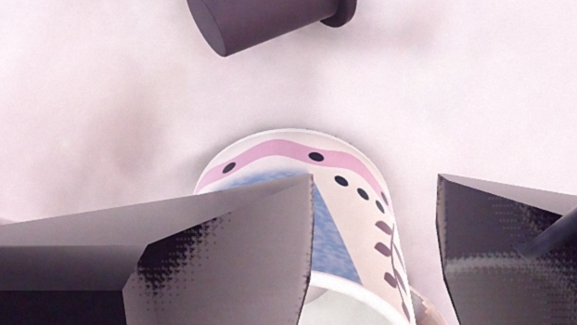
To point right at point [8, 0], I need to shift 11 centimetres to the left and 2 centimetres up.
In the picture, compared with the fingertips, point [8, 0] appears higher.
